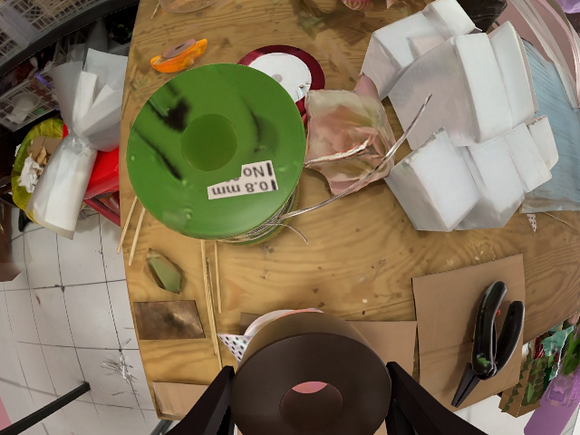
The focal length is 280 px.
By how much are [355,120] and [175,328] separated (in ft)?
0.738

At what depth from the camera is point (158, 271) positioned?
219mm

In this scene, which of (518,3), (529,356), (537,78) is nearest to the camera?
(537,78)

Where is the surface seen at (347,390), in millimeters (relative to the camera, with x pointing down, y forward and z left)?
(61, 83, -20)

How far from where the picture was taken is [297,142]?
0.135m

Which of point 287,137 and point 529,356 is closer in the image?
point 287,137

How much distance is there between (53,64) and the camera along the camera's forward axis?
0.460 meters

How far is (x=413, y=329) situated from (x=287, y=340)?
181 millimetres

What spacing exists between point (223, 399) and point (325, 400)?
49 millimetres

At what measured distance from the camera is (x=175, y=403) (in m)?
0.205

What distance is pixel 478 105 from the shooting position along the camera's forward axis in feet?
0.461

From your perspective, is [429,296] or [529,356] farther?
[529,356]

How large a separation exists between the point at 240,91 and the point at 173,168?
5.4 centimetres

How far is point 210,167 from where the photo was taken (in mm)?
191

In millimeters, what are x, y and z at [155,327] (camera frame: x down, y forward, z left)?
(98, 214, 120)

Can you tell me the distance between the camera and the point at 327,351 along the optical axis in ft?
0.278

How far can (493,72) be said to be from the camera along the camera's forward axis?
13.8cm
